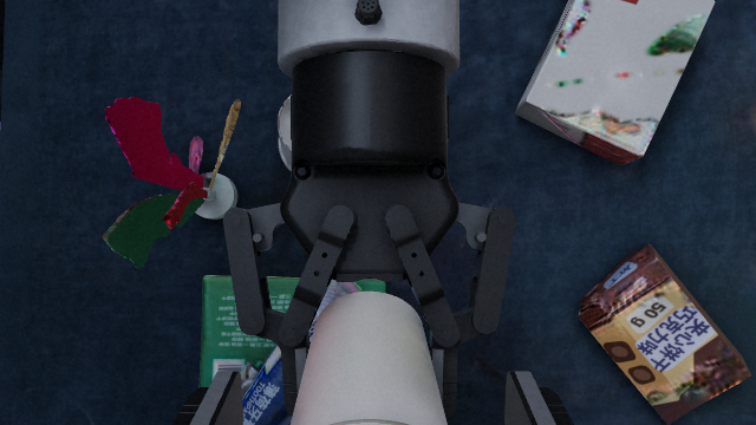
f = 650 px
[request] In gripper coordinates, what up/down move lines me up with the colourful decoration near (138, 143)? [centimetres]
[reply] 4.9 centimetres up
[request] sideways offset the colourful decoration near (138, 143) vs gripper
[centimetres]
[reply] 16.4 centimetres left
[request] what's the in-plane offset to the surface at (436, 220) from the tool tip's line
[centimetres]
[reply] 2.8 centimetres right / 3.3 centimetres up
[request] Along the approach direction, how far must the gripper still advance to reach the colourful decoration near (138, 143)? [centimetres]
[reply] 25.2 centimetres
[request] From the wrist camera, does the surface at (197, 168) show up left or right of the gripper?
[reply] left
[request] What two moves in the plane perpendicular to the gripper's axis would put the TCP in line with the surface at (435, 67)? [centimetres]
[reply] 2.7 centimetres right / 10.2 centimetres up
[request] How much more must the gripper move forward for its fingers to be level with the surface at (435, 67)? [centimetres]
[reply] 10.5 centimetres
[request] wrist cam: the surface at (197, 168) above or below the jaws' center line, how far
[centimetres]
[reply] 1.8 centimetres up
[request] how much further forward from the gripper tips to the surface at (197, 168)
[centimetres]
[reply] 33.4 centimetres
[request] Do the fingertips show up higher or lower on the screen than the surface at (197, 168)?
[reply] lower
